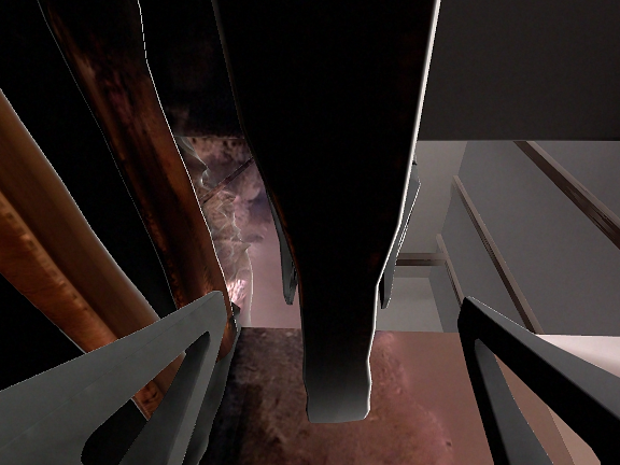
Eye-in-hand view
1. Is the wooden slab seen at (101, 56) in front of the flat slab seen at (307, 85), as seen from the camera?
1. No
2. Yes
1. No
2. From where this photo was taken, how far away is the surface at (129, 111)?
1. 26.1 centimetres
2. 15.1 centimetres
1. 26.1 centimetres
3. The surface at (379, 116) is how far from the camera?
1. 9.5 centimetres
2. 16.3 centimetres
1. 9.5 centimetres
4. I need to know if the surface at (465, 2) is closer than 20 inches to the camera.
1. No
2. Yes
1. No
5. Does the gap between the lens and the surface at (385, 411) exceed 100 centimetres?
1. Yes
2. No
2. No
